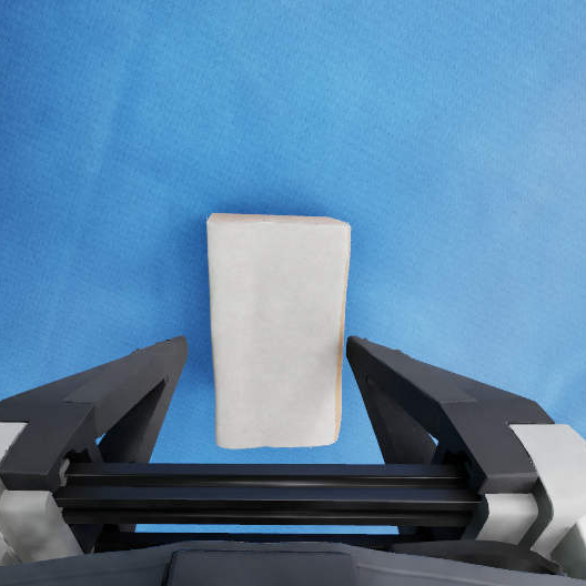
Still short of the point at (39,307) after the jaws advance 0.056 m straight ahead? Answer yes or no. -> no
So is the point at (39,307) left of the fingers, or right of them? -> left
